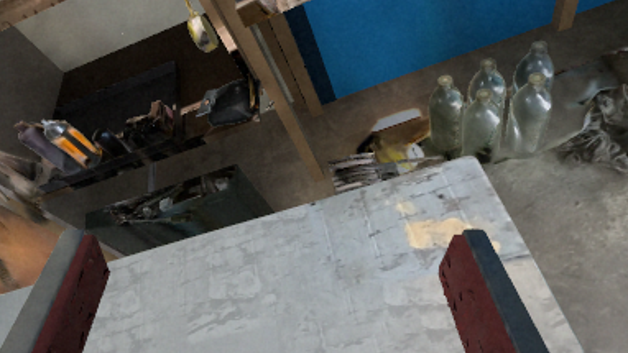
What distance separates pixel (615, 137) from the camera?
About 109.3 centimetres from the camera.
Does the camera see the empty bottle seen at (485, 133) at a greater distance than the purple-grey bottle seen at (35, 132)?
yes
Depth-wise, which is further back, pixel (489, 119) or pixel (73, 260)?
That would be pixel (489, 119).
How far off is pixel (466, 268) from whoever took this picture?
The depth is 10.0 centimetres.
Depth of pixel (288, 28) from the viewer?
The depth is 111.3 centimetres.
